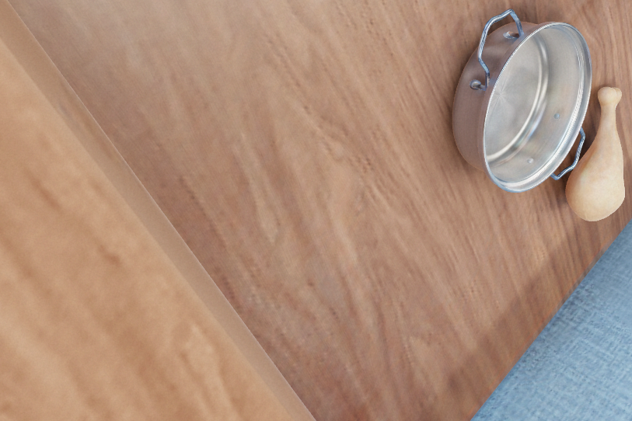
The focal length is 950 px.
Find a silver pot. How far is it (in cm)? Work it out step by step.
Position in the image: (541, 113)
Edges: (501, 188), (544, 22)
Span in the image = √((544 − 501)² + (188 − 22)²) = 171 px
True span ≈ 9.5 cm
Depth = focal length × true span ÷ span in the image = 950 × 9.5 ÷ 171 = 52.8 cm
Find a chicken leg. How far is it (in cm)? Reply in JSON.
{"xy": [591, 173], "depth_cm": 61.1}
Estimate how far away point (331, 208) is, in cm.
47.7
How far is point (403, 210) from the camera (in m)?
0.520
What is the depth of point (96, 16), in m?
0.349
